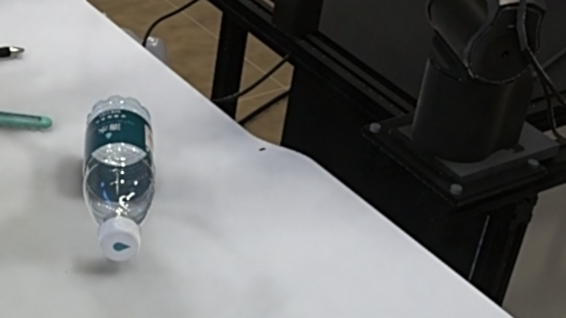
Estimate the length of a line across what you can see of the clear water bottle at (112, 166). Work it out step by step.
Physical span ≈ 5.9 cm
Edge pixels: (83, 166), (154, 166)
Apparent span = 154 - 83 = 71 px
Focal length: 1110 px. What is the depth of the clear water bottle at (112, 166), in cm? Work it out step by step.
Depth = focal length · physical span / apparent span = 1110 · 5.9 / 71 = 92.2 cm
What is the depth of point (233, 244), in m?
0.898
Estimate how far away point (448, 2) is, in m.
0.937
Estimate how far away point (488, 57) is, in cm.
89.6
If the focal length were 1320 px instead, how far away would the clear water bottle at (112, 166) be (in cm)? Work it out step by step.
Depth = focal length · physical span / apparent span = 1320 · 5.9 / 71 = 109.7 cm
